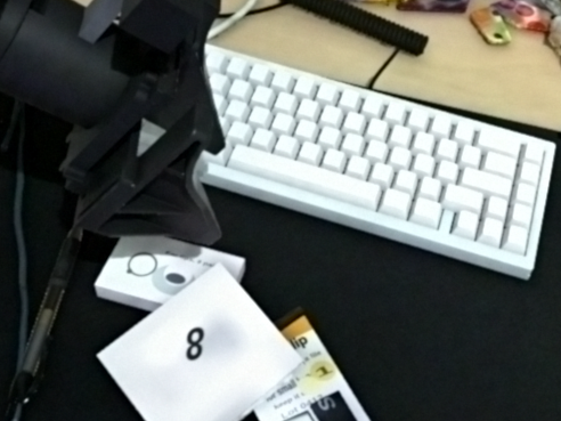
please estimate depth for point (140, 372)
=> Roughly 51.1 centimetres.
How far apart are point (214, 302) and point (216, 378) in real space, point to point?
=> Roughly 4.8 centimetres.
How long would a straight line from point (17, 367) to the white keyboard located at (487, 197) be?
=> About 34.1 centimetres apart.
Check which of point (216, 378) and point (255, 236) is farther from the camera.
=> Point (255, 236) lies farther out.
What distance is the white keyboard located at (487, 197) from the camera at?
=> 59.2 centimetres, roughly.
